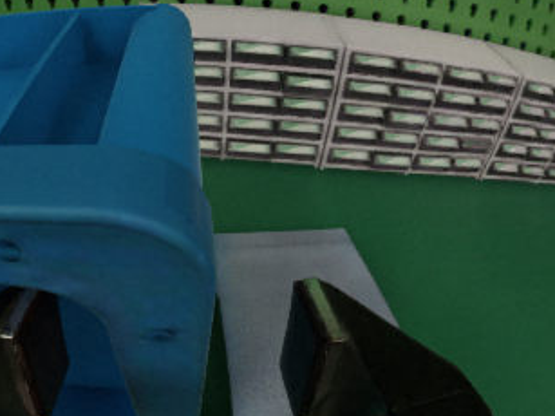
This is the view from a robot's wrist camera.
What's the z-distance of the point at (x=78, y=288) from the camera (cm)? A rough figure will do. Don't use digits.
Six centimetres.
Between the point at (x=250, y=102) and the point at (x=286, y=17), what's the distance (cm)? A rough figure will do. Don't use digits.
Sixteen centimetres.
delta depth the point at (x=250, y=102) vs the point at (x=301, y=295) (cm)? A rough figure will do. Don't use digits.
Fifty centimetres.
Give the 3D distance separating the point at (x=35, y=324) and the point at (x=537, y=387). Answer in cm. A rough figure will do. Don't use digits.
Fifty-nine centimetres.
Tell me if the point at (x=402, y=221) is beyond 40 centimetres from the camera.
Yes.
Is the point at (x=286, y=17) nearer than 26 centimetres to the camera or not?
No.
